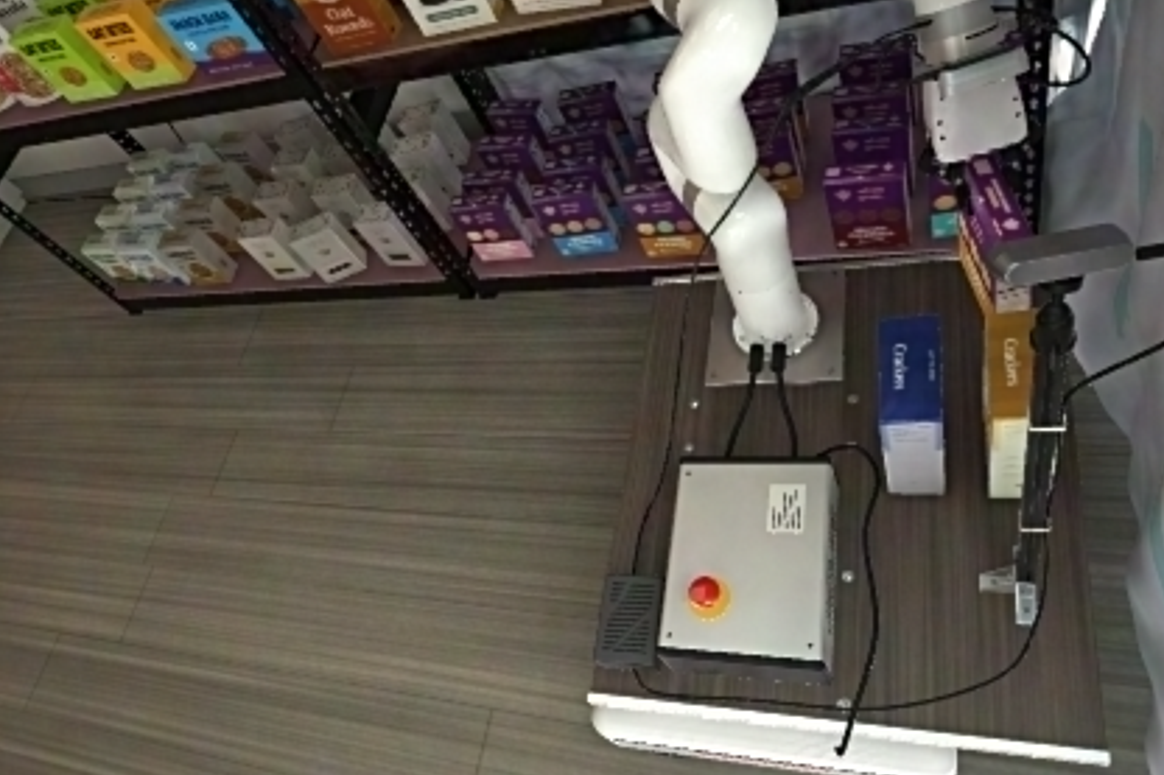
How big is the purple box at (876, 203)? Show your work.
Real span ≈ 14.0 cm
Opposite edges: (828, 208), (908, 200)
Span in the image = √((908 − 828)² + (208 − 200)²) = 80 px
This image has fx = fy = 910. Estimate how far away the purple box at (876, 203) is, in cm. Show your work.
Depth = focal length × real span / span in the image = 910 × 14.0 / 80 = 159.2 cm
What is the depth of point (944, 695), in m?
1.05
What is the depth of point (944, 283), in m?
1.32
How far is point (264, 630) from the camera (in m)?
1.97
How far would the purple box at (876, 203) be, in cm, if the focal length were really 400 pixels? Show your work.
Depth = focal length × real span / span in the image = 400 × 14.0 / 80 = 70.0 cm
